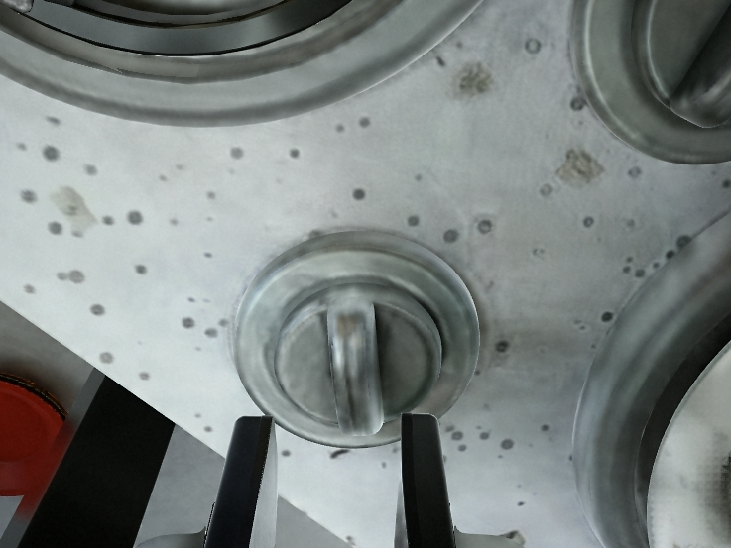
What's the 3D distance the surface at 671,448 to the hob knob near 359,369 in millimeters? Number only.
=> 61
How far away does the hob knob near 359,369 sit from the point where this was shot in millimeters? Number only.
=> 155
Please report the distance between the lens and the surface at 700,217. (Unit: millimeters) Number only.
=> 163
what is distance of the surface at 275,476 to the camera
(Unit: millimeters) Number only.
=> 142
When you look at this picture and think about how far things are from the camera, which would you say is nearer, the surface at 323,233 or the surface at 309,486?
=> surface at 323,233
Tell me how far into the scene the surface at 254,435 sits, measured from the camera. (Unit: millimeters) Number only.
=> 134
